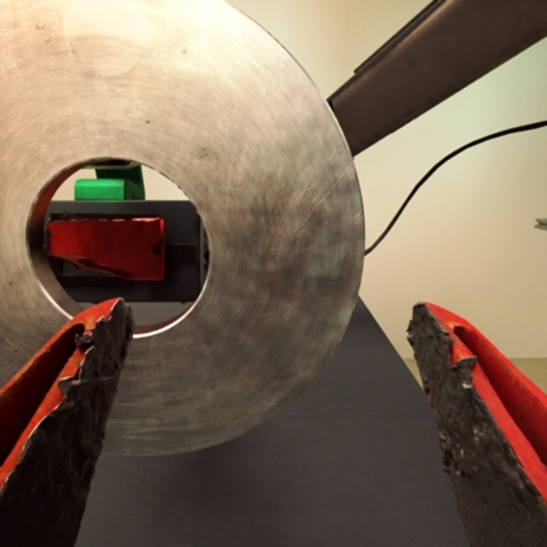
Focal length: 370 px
- aim check on pixel (75, 84), tolerance 5 centimeters
1. No
2. Yes
- 1. No
- For alignment with pixel (202, 76), would you move the gripper left or right?
1. left
2. right
- 1. left
- whats the distance to pixel (351, 538) from the gripper fingers
1. 48.2 centimeters
2. 148.6 centimeters
3. 84.6 centimeters
4. 27.4 centimeters
- 4. 27.4 centimeters
- What's the depth to pixel (75, 84)?
1. 9.2 centimeters
2. 5.4 centimeters
- 1. 9.2 centimeters
